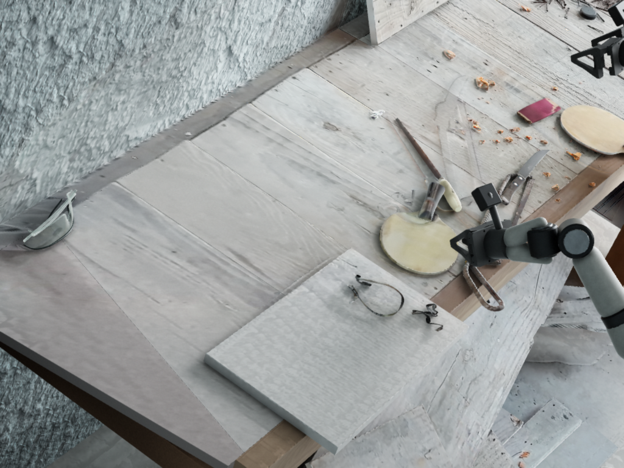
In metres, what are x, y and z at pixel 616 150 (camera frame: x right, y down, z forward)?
(0.653, -0.178, 3.979)

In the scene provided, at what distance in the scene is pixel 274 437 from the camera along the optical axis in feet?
10.27

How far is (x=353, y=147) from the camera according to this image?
378.0 centimetres

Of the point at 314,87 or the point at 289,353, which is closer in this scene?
the point at 289,353

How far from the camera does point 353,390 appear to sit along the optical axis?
3.23m

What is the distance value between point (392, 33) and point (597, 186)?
22.84 inches

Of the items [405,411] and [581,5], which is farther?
[581,5]

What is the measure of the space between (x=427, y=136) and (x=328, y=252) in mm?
476

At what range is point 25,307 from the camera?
321.0cm

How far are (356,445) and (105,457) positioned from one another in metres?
0.69

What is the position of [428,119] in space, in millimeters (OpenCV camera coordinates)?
(244, -242, 3917)

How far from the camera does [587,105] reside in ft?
13.41

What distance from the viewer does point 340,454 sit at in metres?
3.81

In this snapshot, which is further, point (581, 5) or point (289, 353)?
point (581, 5)

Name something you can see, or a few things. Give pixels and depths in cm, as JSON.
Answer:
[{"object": "clear safety glasses", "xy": [47, 235], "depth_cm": 332.0}, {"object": "table tennis paddle", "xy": [415, 242], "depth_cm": 358.9}, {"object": "file", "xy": [450, 192], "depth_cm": 371.4}, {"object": "flat maroon block", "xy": [537, 110], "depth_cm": 402.4}, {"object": "kitchen knife", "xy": [523, 172], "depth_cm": 384.0}]

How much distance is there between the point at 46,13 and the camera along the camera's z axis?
3.06m

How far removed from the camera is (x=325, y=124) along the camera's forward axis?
3815mm

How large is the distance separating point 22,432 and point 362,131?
0.97 meters
